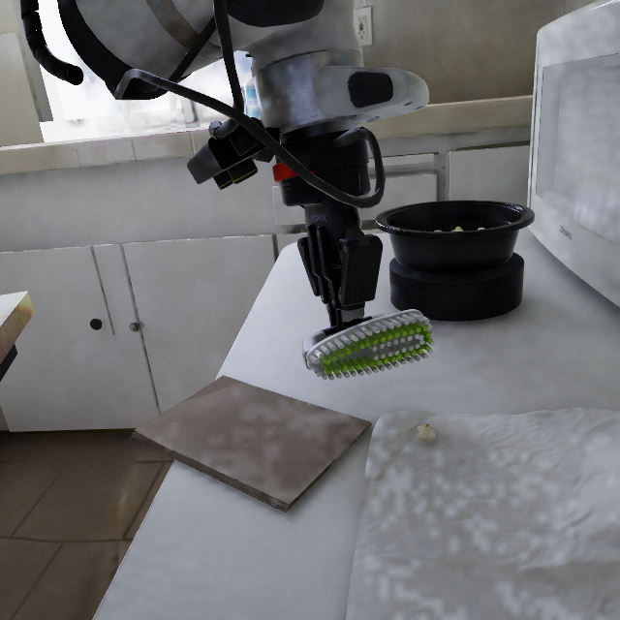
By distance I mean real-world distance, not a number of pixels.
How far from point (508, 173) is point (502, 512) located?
1155 mm

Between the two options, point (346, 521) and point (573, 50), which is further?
point (573, 50)

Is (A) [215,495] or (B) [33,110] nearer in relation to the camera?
(A) [215,495]

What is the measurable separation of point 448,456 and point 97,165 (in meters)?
1.292

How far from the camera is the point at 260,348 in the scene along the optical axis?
556 mm

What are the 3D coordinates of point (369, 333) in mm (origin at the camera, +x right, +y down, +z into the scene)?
(45, 18, 398)

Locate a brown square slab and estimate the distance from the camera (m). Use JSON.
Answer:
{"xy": [291, 453], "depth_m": 0.374}

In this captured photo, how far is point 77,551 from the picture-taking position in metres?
1.314

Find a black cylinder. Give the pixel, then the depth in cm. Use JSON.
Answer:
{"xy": [460, 295], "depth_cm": 55.9}

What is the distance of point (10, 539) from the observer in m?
1.376

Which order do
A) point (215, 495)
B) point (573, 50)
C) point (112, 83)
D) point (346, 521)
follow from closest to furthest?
point (346, 521), point (215, 495), point (112, 83), point (573, 50)

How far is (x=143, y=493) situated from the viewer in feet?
4.910

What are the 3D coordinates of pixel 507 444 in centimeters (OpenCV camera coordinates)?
(13.5, 9.2, 35.7)

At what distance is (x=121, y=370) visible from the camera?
1626mm

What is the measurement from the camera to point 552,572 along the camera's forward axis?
26.0 cm

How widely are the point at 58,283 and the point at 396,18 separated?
4.344 ft

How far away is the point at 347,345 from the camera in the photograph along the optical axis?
41.2cm

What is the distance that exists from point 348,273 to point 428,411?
0.423ft

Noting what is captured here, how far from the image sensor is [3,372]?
0.548m
